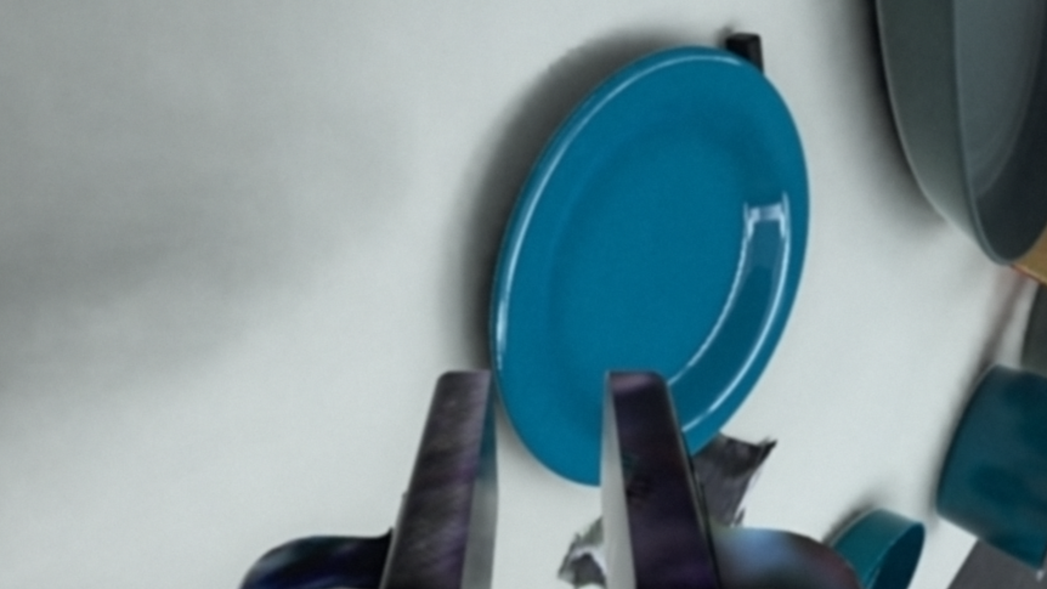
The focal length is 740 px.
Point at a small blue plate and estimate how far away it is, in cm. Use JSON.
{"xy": [703, 300], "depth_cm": 17.6}
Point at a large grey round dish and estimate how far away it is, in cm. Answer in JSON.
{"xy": [991, 35], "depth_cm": 26.3}
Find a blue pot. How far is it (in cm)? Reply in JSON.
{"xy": [1022, 437], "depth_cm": 35.3}
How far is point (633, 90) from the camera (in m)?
0.131
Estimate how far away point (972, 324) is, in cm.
35.5
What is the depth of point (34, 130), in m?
0.079
